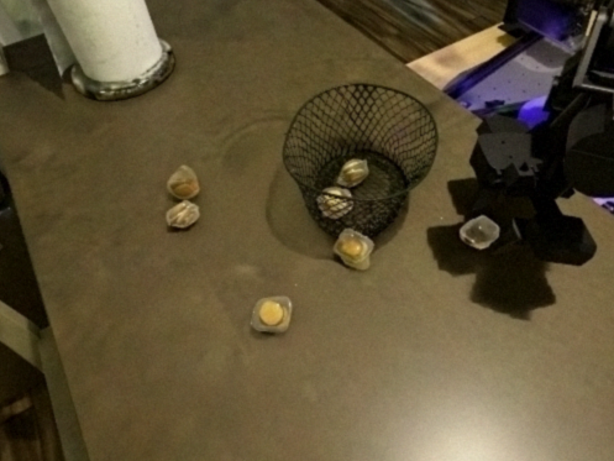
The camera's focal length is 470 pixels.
Q: what depth is point (229, 232) at
In cm, please. Reply in plain English.
A: Relative to the camera, point (229, 232) sits at a depth of 61.3 cm.
Q: Compute the norm of the vector from the paper towel holder @ (79, 78) to the clear plastic food container @ (473, 235). In cm, please. Reply in plain English.
A: A straight line from the paper towel holder @ (79, 78) to the clear plastic food container @ (473, 235) would be 69.5 cm long.
Q: the white paper towel roll @ (71, 5) vs the paper towel holder @ (79, 78), which is further away
Reply in plain English.
A: From the camera's viewpoint, the farther of the white paper towel roll @ (71, 5) and the paper towel holder @ (79, 78) is the paper towel holder.
Q: what is distance of the black basket @ (402, 193) to the camera
In cm, please. Reply in plain English.
A: Relative to the camera, the black basket @ (402, 193) sits at a depth of 49.5 cm.
Q: Given point (158, 33) and the clear plastic food container @ (473, 235), return the one closer to the camera. Reply in plain English.
A: Comparing point (158, 33) with the clear plastic food container @ (473, 235), the nearer to the camera is the clear plastic food container @ (473, 235).
